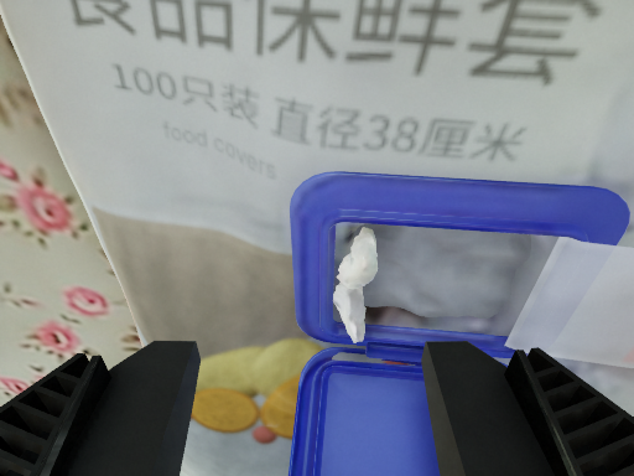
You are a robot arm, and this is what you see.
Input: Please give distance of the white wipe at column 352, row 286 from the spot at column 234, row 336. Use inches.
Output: 1.8
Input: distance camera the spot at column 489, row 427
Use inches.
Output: 3.1
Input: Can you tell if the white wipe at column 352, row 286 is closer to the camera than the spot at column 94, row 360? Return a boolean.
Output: False
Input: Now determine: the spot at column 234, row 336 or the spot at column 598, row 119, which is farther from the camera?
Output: spot at column 234, row 336
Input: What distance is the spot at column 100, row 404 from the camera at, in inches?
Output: 3.3
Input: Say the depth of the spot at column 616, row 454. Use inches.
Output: 2.8
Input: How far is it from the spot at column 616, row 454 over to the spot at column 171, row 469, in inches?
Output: 2.9
